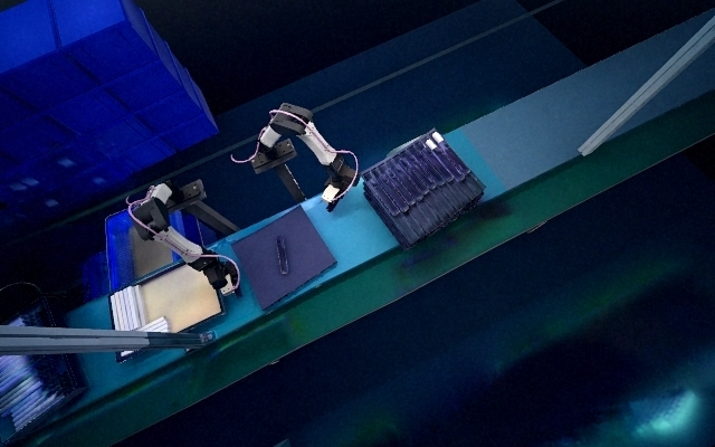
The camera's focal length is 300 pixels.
the surface at x=152, y=48 camera depth = 1.97m
depth of the dark slotted rack near x=459, y=192 = 1.22m
spatial distance the dark slotted rack near x=459, y=192 to the dark purple tube near x=390, y=206 = 0.30m
the beige tray floor near x=186, y=284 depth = 1.37m
the dark purple tube near x=390, y=206 range from camera = 1.19m
Distance (the beige tray floor near x=186, y=284, the dark purple slab near x=254, y=254) = 0.34m
